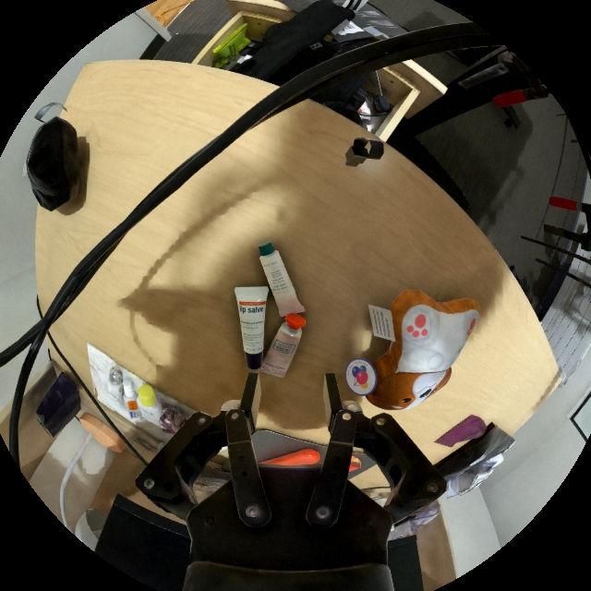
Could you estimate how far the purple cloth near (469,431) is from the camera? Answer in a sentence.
From the lens, the purple cloth near (469,431) is about 291 millimeters away.
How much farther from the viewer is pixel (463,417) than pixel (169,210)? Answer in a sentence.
The camera's distance to pixel (463,417) is greater than its distance to pixel (169,210) by 114 millimeters.
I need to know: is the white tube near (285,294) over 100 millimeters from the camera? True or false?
True
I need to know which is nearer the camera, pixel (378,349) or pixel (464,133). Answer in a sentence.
Of pixel (464,133) and pixel (378,349), the one nearer the lens is pixel (378,349).
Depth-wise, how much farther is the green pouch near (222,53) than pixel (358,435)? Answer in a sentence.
The green pouch near (222,53) is farther from the camera than pixel (358,435) by 93 millimeters.
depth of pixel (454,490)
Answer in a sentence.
In camera coordinates, pixel (454,490) has a depth of 317 millimeters.
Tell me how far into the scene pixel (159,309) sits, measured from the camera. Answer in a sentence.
From the lens, pixel (159,309) is about 208 millimeters away.
